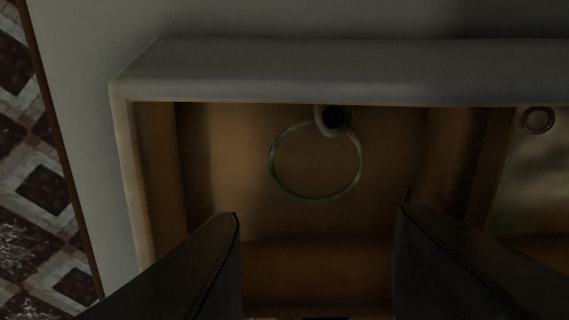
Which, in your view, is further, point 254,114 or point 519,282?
point 254,114

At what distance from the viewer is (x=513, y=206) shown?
9.5 centimetres

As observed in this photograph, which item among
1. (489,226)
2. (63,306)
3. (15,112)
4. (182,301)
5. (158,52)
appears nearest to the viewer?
(182,301)

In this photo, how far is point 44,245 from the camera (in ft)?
3.517

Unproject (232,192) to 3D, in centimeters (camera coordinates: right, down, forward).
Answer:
(-1.0, 0.7, 9.6)

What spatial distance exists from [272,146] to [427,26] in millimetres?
34

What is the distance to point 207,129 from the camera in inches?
3.51

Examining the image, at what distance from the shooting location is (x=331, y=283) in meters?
0.090

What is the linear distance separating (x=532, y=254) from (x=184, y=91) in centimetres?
7.6

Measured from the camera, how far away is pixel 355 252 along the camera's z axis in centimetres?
9.8

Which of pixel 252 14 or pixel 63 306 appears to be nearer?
pixel 252 14

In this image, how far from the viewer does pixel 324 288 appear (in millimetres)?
89

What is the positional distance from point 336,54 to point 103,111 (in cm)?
4.7

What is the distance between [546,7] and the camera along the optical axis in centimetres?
8.2

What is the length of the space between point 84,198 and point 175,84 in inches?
2.00

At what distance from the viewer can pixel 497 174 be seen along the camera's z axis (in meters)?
0.093

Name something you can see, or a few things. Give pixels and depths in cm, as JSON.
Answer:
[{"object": "ring", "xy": [326, 120], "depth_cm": 8.3}]

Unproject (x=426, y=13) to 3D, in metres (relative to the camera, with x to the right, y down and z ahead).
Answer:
(0.024, -0.025, 0.082)
